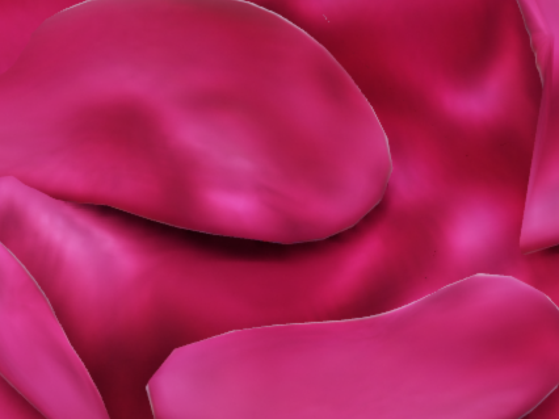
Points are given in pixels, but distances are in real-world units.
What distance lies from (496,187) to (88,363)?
0.058m

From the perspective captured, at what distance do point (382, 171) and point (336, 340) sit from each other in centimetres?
3.0

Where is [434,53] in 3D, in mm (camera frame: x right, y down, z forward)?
(23, -23, 195)

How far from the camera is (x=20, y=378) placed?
0.498ft

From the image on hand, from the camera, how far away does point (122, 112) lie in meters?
0.171

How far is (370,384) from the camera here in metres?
0.148

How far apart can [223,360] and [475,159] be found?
0.162 ft

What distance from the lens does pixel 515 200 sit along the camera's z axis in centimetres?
17.0

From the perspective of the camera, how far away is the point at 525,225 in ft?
0.517

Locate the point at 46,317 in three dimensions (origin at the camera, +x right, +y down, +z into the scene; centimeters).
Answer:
(-2.7, 1.3, 15.4)

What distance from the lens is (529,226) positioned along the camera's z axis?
15.7 centimetres

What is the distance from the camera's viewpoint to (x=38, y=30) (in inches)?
7.21

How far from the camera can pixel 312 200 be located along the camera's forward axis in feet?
0.541
